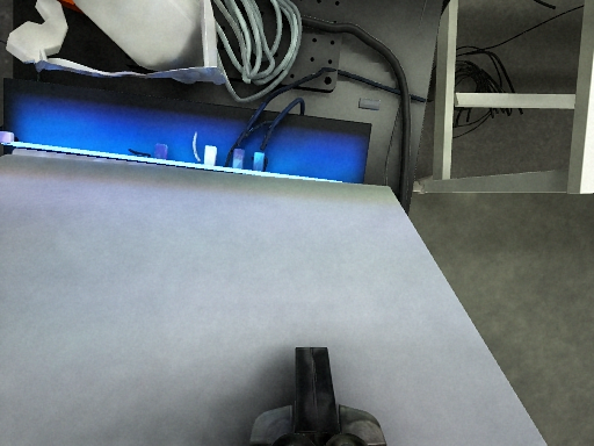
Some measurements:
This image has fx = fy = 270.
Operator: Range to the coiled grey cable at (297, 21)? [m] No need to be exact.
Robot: 0.36
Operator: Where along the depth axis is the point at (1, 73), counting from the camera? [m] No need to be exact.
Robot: 1.15
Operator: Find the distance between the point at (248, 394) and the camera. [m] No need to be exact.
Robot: 0.11
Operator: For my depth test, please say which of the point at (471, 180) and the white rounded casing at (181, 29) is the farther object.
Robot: point at (471, 180)
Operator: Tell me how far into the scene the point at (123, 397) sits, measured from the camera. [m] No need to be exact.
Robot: 0.10
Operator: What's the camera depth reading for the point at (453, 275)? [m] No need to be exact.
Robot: 1.28
